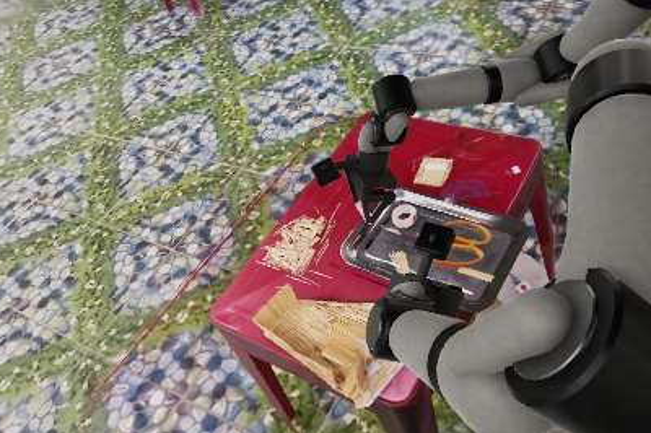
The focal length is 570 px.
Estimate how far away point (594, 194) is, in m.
0.361
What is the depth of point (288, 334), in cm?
99.4
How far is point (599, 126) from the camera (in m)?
0.400
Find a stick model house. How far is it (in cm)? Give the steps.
Location: (337, 334)
Edges: (281, 289), (392, 377)
Size in pixels = sqrt((392 - 281)**2 + (377 - 289)**2) = 142 px
Physical size ~ 24.8 cm
Depth = focal length * physical size / size in pixels = 570 * 24.8 / 142 = 99.5 cm
